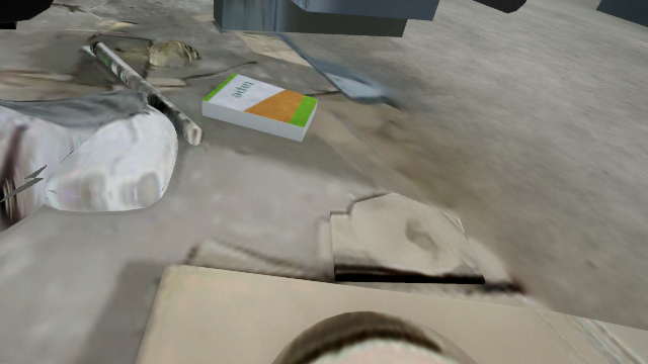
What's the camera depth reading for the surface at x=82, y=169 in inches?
It's roughly 8.9 inches from the lens.
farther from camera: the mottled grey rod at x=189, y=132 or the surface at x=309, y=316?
The mottled grey rod at x=189, y=132 is farther.
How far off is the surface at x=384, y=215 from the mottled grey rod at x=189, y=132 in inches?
Roughly 6.8 inches.
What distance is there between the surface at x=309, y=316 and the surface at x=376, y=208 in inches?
About 4.7 inches apart.
